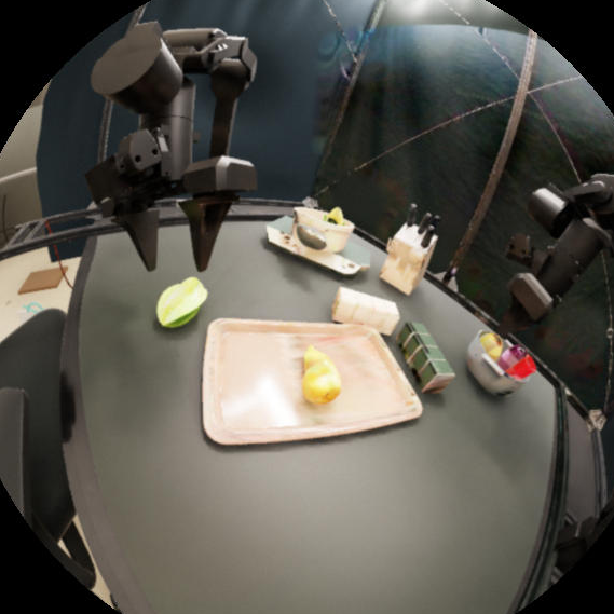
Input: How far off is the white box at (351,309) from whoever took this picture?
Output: Roughly 33 centimetres.
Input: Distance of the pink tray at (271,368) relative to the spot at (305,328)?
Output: Roughly 8 centimetres.
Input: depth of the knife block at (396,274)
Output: Roughly 48 centimetres.
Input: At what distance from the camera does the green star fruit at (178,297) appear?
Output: Roughly 24 centimetres.
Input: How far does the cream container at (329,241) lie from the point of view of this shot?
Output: Roughly 43 centimetres.
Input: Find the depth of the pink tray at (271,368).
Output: Roughly 24 centimetres.
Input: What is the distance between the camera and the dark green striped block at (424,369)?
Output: Roughly 27 centimetres.
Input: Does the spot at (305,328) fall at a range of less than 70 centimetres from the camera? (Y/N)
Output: Y.
